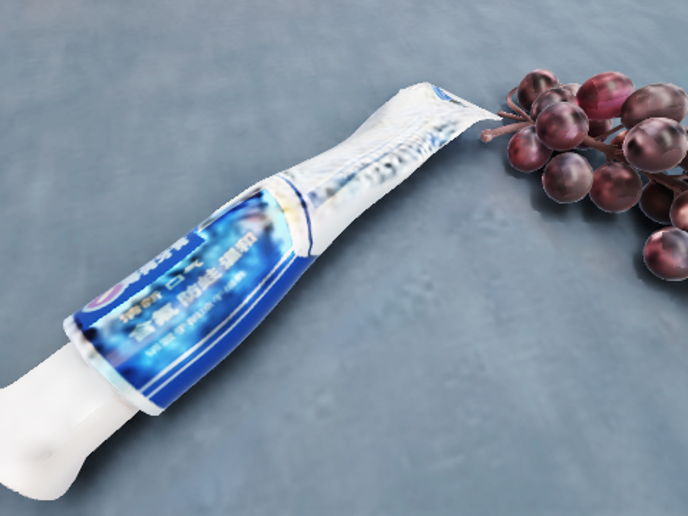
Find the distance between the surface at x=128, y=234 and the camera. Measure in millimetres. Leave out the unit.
159
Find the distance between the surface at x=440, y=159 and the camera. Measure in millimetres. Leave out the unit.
184
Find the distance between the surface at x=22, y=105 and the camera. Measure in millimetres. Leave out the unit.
189
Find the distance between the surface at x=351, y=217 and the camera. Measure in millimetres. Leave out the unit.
137
